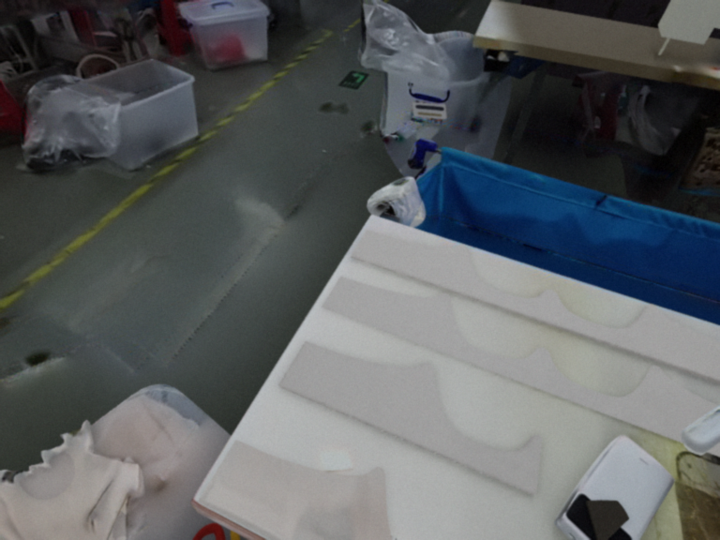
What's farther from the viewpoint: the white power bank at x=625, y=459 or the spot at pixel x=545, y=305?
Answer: The spot at pixel x=545, y=305
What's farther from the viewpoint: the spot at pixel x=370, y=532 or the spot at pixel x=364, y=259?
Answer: The spot at pixel x=364, y=259
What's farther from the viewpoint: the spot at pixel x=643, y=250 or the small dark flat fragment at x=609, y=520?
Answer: The spot at pixel x=643, y=250
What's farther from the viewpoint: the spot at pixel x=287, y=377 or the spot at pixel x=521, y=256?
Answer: The spot at pixel x=521, y=256
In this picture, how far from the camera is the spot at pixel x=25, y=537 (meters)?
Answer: About 0.482 m
